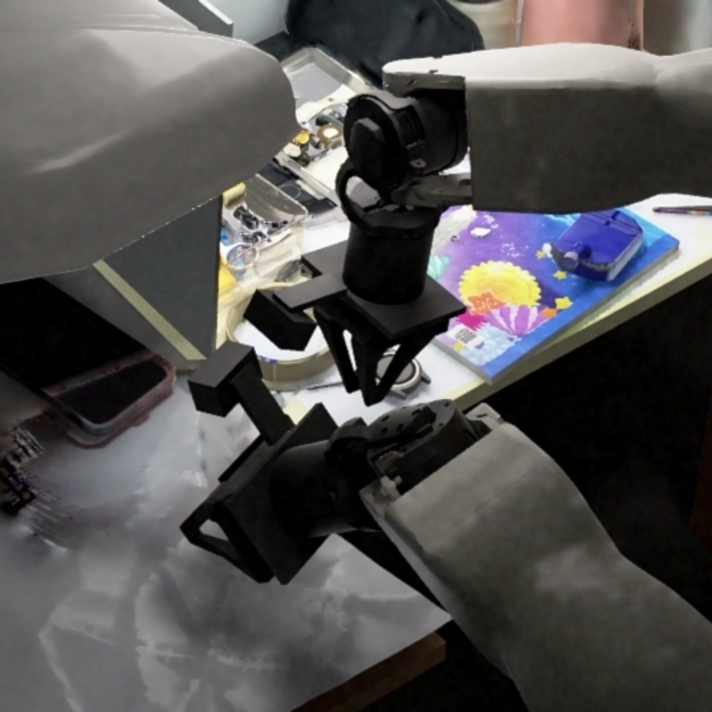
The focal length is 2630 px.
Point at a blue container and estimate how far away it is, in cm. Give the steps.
Location: (618, 234)
Endpoints: (573, 222), (624, 266)
Apparent span = √((624 − 573)² + (266 − 222)²) = 67 px
True span ≈ 5.2 cm
Distance = focal length × true span / apparent span = 2630 × 5.2 / 67 = 204.1 cm
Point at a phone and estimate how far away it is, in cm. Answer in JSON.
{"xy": [114, 374], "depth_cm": 187.0}
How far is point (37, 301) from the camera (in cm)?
192.2
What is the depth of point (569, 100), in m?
1.655
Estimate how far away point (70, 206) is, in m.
1.613
